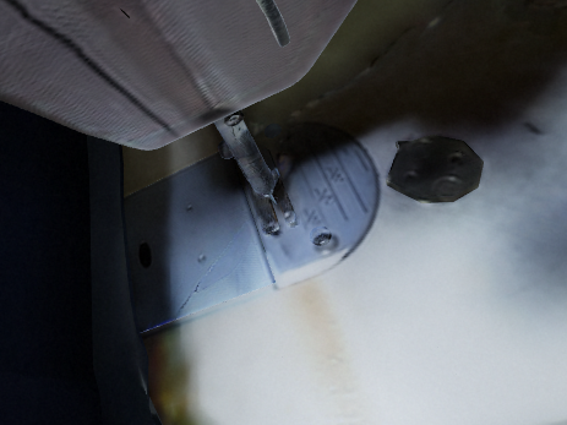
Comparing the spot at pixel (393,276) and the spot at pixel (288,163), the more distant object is the spot at pixel (288,163).
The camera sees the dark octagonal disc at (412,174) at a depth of 14 centimetres.
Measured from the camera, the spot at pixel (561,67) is 15 centimetres away.
